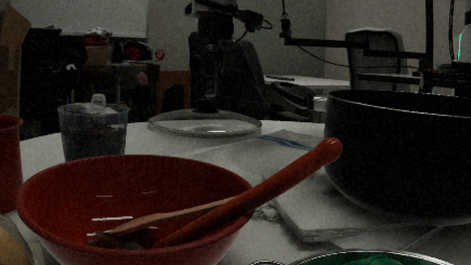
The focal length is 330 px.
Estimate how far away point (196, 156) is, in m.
0.46
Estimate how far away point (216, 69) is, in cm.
65.0
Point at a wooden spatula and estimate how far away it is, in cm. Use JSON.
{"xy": [182, 214], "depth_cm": 21.1}
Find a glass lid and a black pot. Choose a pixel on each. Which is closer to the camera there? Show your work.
Glass lid: at (191, 119), depth ~ 63.3 cm
Black pot: at (426, 140), depth ~ 22.4 cm
Depths: 22.4 < 63.3
Closer to the camera: black pot
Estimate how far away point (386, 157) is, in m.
0.24
